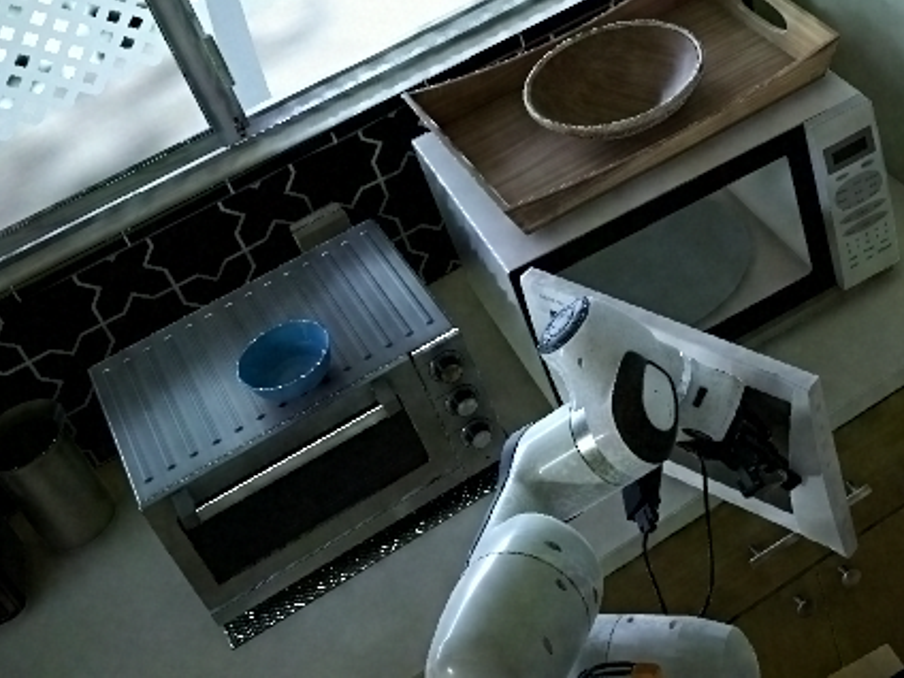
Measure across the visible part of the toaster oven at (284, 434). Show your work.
True size ≈ 41.5 cm
Edges: (145, 518), (458, 330)
Size in pixels = √((458 - 145)² + (518 - 330)²) = 365 px
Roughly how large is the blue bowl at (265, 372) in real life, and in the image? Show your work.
True size ≈ 11.8 cm
Edges: (255, 392), (321, 325)
Size in pixels = √((321 - 255)² + (392 - 325)²) = 94 px
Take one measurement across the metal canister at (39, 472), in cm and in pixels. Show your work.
True size ≈ 21.2 cm
Edges: (5, 411), (81, 547)
Size in pixels = √((81 - 5)² + (547 - 411)²) = 156 px
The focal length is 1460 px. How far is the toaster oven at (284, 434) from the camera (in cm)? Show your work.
Distance = focal length · true size / size in pixels = 1460 · 41.5 / 365 = 166.0 cm
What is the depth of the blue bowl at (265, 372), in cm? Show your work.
Distance = focal length · true size / size in pixels = 1460 · 11.8 / 94 = 183.3 cm
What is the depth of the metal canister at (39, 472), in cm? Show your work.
Distance = focal length · true size / size in pixels = 1460 · 21.2 / 156 = 198.4 cm
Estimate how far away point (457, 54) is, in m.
2.16
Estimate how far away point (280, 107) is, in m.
2.15
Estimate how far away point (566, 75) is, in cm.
201.7
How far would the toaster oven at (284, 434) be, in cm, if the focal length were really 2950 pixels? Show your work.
Distance = focal length · true size / size in pixels = 2950 · 41.5 / 365 = 335.4 cm
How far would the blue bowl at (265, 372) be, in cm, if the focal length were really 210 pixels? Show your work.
Distance = focal length · true size / size in pixels = 210 · 11.8 / 94 = 26.4 cm
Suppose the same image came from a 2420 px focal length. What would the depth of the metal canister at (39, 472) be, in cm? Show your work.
Distance = focal length · true size / size in pixels = 2420 · 21.2 / 156 = 328.9 cm
